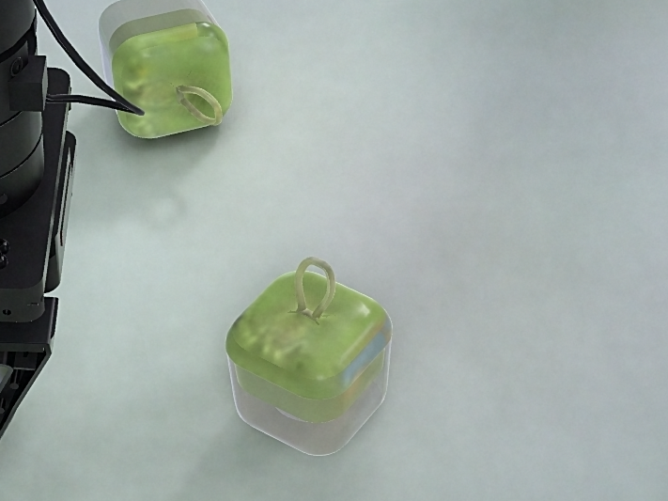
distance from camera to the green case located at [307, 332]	0.63 m
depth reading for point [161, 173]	0.75 m
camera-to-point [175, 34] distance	0.74 m
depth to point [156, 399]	0.67 m
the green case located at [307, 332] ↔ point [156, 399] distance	0.07 m
